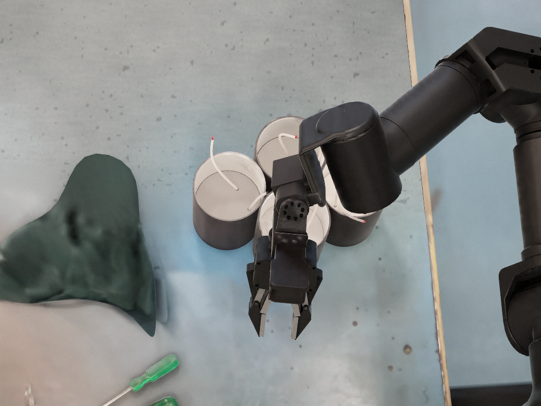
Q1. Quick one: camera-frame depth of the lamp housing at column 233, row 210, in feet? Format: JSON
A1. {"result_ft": 7}

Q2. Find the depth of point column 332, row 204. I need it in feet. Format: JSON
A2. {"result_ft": 7}

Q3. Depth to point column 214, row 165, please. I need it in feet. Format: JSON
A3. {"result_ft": 7}

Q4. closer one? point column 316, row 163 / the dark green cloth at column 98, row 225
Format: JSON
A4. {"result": "point column 316, row 163"}

